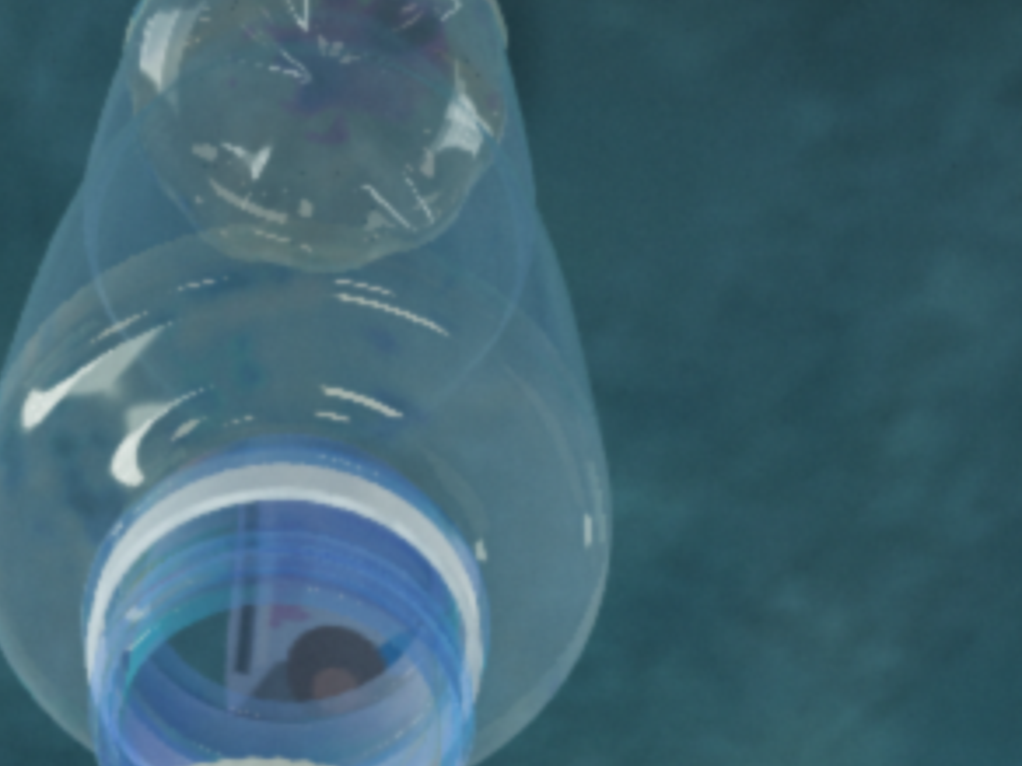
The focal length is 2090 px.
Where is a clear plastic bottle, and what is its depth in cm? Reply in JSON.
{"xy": [306, 529], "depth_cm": 15.4}
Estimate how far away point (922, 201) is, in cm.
32.2
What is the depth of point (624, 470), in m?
0.34
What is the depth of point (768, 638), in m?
0.36
